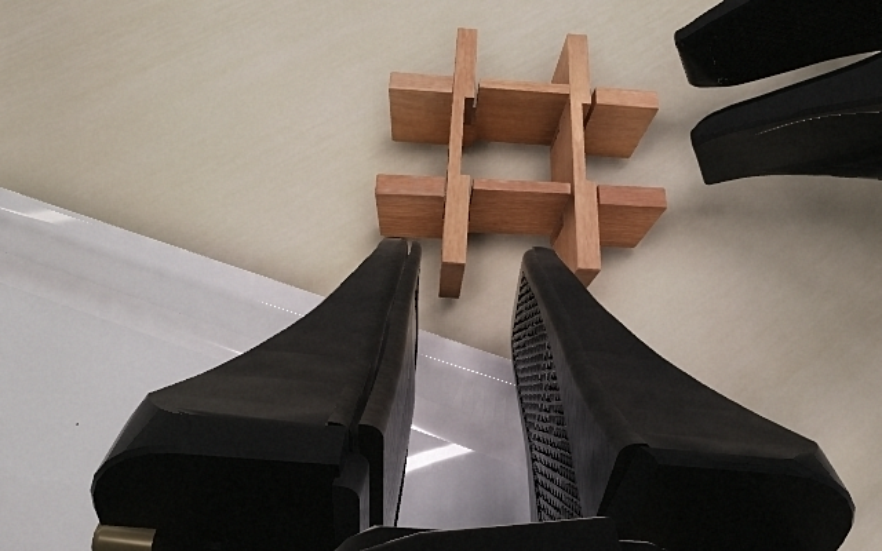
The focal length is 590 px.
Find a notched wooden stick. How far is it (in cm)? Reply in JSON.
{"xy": [451, 229], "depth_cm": 14.4}
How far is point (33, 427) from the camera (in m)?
0.143
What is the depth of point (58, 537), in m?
0.134
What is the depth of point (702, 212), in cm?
17.8
